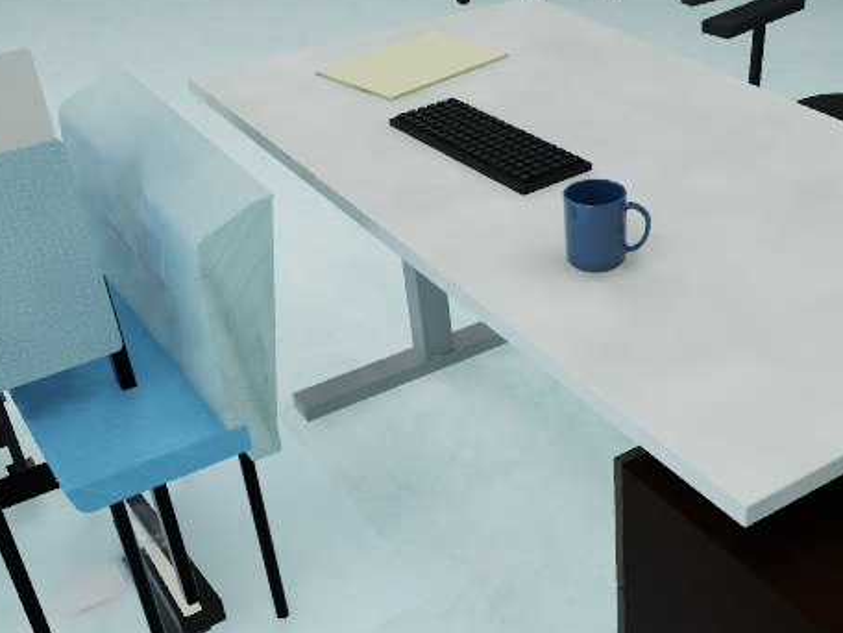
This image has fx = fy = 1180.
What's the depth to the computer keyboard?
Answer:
1.85 meters
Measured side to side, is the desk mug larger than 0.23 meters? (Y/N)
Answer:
N
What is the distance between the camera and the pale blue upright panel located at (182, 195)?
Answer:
1.61 meters
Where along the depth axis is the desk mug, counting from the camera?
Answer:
1.45 meters
